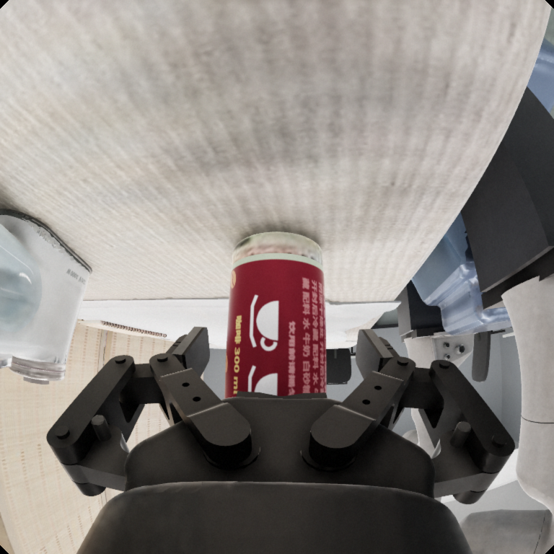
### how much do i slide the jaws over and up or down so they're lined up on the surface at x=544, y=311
The offset is 24.1 centimetres to the right and 0.5 centimetres up.

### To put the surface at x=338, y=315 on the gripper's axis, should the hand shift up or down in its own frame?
In the gripper frame, pointing straight at the surface at x=338, y=315 requires the gripper to move down.

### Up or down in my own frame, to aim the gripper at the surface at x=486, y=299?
To aim directly at the surface at x=486, y=299, the end effector must shift, in its own frame, down.

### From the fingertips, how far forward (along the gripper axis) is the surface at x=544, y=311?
Estimated 0.9 centimetres.

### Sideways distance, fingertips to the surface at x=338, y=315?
Something like 7.3 centimetres to the right.

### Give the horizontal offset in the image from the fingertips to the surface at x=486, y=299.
Just about 25.6 centimetres to the right.

